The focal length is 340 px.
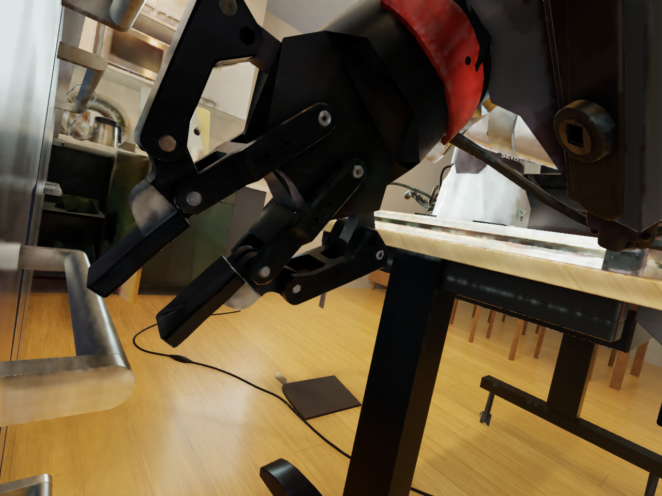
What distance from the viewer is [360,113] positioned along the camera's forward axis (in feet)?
0.476

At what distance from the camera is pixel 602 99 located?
11.2 centimetres

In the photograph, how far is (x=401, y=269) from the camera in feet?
1.841

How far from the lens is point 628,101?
10.6 centimetres

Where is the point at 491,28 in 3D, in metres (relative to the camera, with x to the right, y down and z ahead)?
(0.062, -0.085, 0.133)

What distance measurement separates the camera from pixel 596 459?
1433 mm

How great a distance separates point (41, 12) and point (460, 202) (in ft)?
1.919

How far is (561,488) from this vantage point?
1195 mm

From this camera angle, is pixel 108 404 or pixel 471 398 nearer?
pixel 108 404

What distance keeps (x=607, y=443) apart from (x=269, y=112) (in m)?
1.616

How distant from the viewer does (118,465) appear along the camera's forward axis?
2.975 feet

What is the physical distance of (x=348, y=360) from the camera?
1945 mm

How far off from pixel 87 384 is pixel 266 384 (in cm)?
151.7

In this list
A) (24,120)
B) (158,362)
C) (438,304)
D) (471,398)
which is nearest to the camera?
(24,120)

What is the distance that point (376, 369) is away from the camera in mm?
582

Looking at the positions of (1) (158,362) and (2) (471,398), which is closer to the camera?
(1) (158,362)

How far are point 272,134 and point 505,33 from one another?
9.7 centimetres

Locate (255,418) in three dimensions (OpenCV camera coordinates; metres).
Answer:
(-0.270, 0.611, 1.234)

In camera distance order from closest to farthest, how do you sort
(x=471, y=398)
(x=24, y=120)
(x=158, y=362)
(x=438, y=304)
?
1. (x=24, y=120)
2. (x=438, y=304)
3. (x=158, y=362)
4. (x=471, y=398)

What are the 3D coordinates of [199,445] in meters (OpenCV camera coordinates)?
(-0.398, 0.598, 1.041)

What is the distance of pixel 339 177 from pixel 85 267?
0.149 meters

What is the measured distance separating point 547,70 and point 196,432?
1.273 metres

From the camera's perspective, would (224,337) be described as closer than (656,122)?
No
